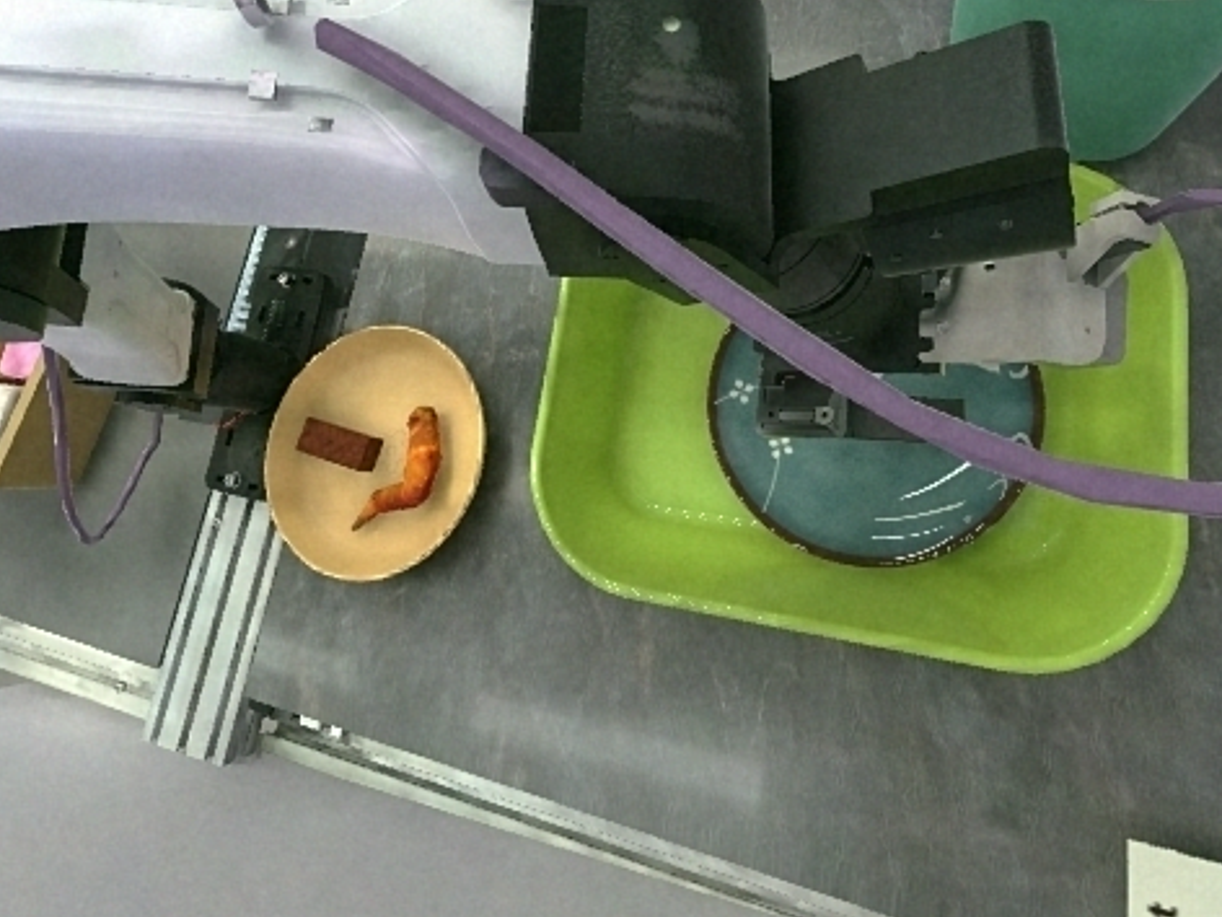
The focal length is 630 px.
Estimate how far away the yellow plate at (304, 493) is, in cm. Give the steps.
Physical size ≈ 20.1 cm
Opposite edges: (374, 327), (374, 580)
Size in the image = 580 − 327 = 253 px
Distance from the camera = focal length × physical size / size in the image = 630 × 20.1 / 253 = 50.1 cm
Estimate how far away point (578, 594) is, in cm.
46.4
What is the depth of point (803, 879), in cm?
39.2
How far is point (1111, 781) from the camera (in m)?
0.364
